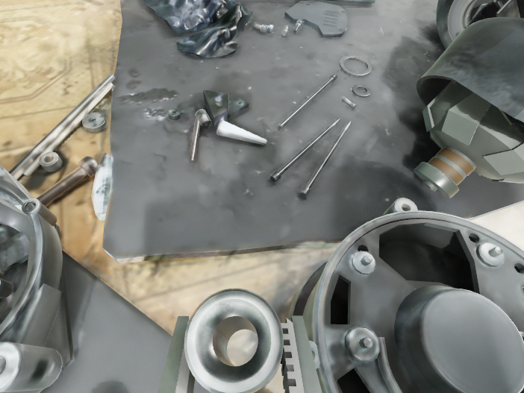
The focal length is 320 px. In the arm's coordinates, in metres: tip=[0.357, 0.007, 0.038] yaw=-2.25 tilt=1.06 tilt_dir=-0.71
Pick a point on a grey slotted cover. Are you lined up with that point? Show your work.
Grey slotted cover: at (337, 25)
Where the gripper would land if lowered vertically: (232, 360)
Offset right in the picture ≈ 0.128 m
Offset up in the picture ≈ 0.377 m
Picture right, in the arm's axes = (cos(yaw), sin(yaw)) = (cos(-2.25), sin(-2.25)) = (-0.628, -0.778)
Picture up, in the arm's axes = (-sin(yaw), cos(yaw)) = (0.778, -0.628)
Move = offset right × picture right + offset up × picture up = 0.128 × (-0.628, -0.778) + 0.377 × (0.778, -0.628) = (0.213, -0.336) m
New position = tip + move = (0.357, 0.007) + (0.213, -0.336) = (0.570, -0.329) m
Distance to move = √(0.213² + (-0.336)²) = 0.398 m
Lined up (within 0.02 m)? 0.398 ≥ 0.02, so no
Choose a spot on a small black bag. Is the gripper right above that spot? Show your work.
Small black bag: at (213, 48)
Where the gripper would land if lowered vertically: (232, 360)
Offset right in the picture ≈ -0.026 m
Offset up in the picture ≈ 0.313 m
Picture right, in the arm's axes = (cos(yaw), sin(yaw)) = (cos(-2.25), sin(-2.25)) = (-0.628, -0.778)
Picture up, in the arm's axes = (-sin(yaw), cos(yaw)) = (0.778, -0.628)
Move = offset right × picture right + offset up × picture up = -0.026 × (-0.628, -0.778) + 0.313 × (0.778, -0.628) = (0.260, -0.176) m
New position = tip + move = (0.357, 0.007) + (0.260, -0.176) = (0.617, -0.169) m
Distance to move = √(0.260² + (-0.176)²) = 0.314 m
Lined up (within 0.02 m)? 0.314 ≥ 0.02, so no
